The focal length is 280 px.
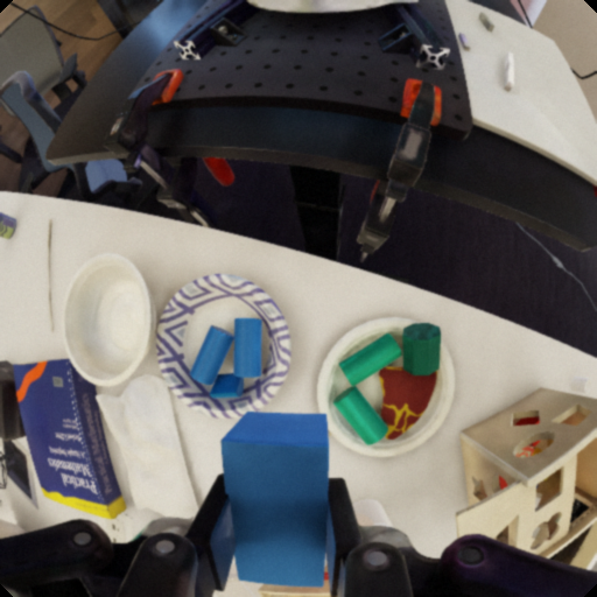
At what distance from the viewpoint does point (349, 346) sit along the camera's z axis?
11.23 inches

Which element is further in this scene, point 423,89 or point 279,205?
point 279,205

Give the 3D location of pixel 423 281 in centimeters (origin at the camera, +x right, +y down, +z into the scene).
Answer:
(48.7, -6.6, 103.3)

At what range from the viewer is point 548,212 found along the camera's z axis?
6.00 inches

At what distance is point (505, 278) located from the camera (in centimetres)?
99.7

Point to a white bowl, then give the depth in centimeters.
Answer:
(98,301), 31.9 centimeters

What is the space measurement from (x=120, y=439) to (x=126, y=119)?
35.8cm

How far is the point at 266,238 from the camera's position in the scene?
3.656ft

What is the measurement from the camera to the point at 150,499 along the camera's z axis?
0.895 feet

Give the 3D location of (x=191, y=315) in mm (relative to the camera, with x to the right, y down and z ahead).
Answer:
(-121, 19, 308)

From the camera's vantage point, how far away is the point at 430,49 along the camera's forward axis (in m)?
0.15

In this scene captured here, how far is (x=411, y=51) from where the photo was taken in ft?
0.53

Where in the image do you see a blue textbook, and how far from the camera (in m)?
(92, 487), 0.260 m

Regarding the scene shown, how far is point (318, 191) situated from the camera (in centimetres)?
39.8

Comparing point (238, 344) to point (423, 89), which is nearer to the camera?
point (423, 89)

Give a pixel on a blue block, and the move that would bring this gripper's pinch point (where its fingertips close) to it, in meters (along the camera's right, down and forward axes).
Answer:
[276, 539], offset (-0.001, 0.004, -0.017)

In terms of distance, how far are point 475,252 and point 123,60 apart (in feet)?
4.14

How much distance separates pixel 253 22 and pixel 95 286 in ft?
1.20

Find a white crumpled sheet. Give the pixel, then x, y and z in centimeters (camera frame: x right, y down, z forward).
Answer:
(145, 395), at (-19.4, 12.3, 30.9)

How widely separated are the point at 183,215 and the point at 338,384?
243 millimetres

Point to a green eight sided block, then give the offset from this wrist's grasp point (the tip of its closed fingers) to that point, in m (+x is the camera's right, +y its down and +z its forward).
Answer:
[415, 358], offset (0.117, -0.011, 0.169)
